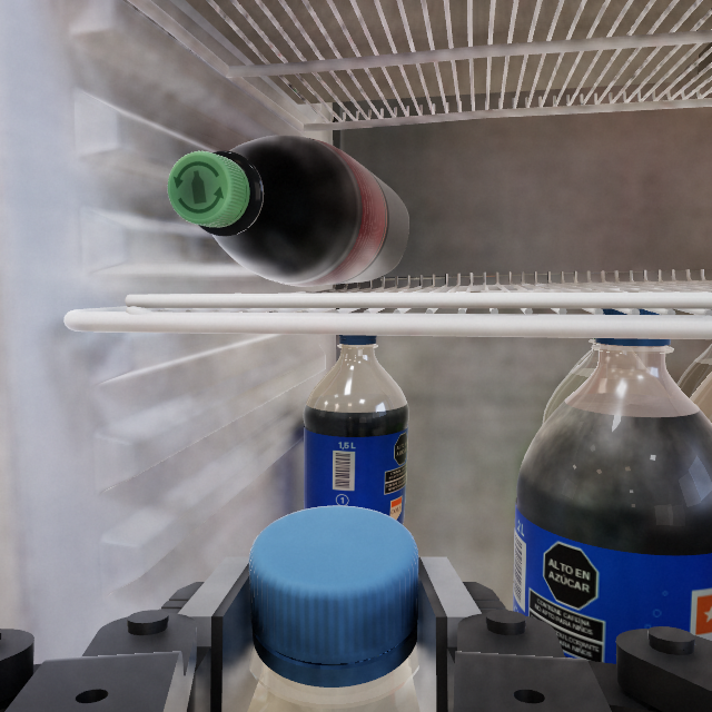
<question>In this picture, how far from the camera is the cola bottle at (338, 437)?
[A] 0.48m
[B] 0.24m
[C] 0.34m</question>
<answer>A</answer>
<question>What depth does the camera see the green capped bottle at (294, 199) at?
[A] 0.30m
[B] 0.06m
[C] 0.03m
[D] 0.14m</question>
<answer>A</answer>
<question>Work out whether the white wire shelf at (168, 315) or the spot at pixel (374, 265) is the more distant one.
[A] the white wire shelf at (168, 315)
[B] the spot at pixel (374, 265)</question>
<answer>B</answer>
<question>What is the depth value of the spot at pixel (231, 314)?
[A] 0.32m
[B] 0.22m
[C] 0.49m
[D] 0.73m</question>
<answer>B</answer>
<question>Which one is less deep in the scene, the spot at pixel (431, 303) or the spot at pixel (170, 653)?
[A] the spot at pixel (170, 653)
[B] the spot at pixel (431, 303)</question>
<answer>A</answer>
